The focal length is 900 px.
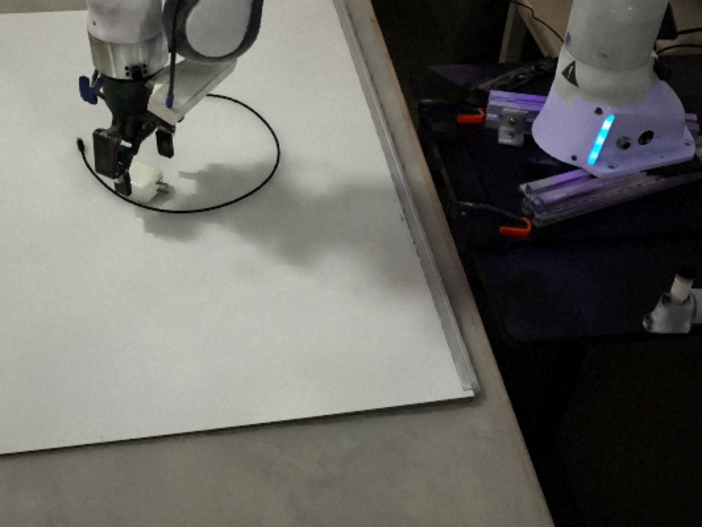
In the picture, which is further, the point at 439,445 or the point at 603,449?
the point at 603,449

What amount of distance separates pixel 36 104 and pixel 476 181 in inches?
25.62

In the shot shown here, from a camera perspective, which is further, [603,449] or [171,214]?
[603,449]

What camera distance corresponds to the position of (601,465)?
182.7cm

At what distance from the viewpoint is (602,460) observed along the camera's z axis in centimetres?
183.7

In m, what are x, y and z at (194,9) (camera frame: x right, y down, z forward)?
(-0.156, -0.252, 0.895)

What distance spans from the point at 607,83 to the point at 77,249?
694 mm

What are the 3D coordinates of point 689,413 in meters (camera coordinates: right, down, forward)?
(0.716, 0.317, 1.936)

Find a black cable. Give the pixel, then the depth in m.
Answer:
(81, 148), 1.237 m

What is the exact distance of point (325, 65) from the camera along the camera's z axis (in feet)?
4.675

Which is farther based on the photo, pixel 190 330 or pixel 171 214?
pixel 171 214

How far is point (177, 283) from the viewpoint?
3.503 ft

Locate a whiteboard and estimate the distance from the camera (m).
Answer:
(224, 316), 1.033 m

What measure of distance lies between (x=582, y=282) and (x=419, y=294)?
22.7 cm

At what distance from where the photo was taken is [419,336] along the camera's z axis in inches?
40.24

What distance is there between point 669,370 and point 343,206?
3.750ft

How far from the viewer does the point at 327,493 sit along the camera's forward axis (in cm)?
88.2

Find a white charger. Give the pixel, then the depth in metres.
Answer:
(142,177), 1.163 metres

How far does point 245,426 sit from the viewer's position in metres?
0.928

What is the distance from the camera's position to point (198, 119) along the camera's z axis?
51.54 inches
